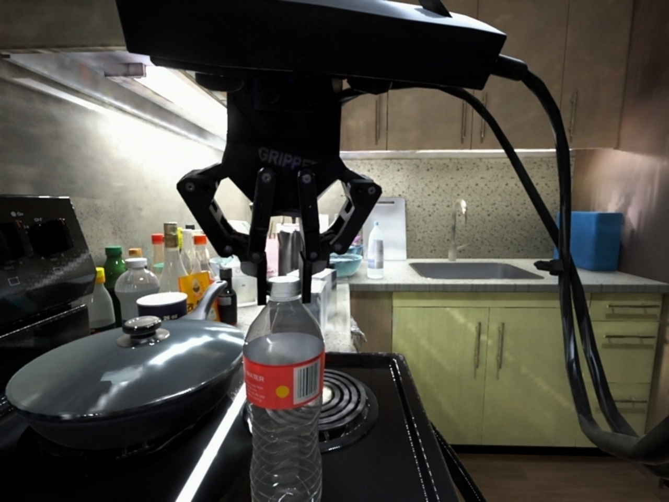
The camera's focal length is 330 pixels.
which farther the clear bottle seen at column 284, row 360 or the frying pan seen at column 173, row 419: the frying pan
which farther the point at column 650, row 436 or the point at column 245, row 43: the point at column 245, row 43
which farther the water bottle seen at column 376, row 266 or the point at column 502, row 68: the water bottle seen at column 376, row 266
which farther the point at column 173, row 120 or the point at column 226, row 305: the point at column 173, row 120
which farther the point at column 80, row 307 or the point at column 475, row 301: the point at column 475, row 301
